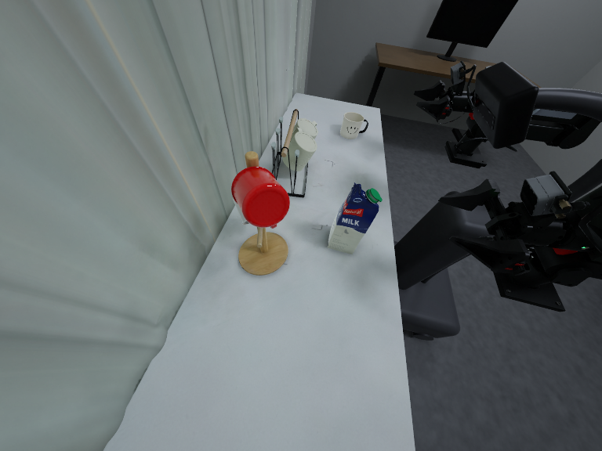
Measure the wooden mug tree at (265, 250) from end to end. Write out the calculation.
True size ≈ 13.7 cm
Edges: (248, 273), (278, 234)
Size in the image = √((278 - 248)² + (273 - 234)²) = 49 px
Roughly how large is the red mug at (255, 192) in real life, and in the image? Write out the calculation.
True size ≈ 9.5 cm
Edges: (239, 172), (279, 222)
Size in the image = √((279 - 239)² + (222 - 172)²) = 64 px
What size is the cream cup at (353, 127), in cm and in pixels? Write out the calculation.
True size ≈ 12.2 cm
Edges: (351, 139), (357, 113)
Size in the image = √((357 - 351)² + (139 - 113)²) = 27 px
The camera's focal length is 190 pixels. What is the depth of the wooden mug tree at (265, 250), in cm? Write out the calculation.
Depth = focal length · true size / size in the image = 190 · 13.7 / 49 = 53.1 cm
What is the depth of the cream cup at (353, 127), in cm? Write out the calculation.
Depth = focal length · true size / size in the image = 190 · 12.2 / 27 = 85.9 cm
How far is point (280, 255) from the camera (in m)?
0.526
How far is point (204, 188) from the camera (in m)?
0.442
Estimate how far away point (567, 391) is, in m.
1.041
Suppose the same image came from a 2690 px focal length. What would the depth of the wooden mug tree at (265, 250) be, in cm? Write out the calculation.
Depth = focal length · true size / size in the image = 2690 · 13.7 / 49 = 752.1 cm
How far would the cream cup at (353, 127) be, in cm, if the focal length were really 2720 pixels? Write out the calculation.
Depth = focal length · true size / size in the image = 2720 · 12.2 / 27 = 1229.0 cm
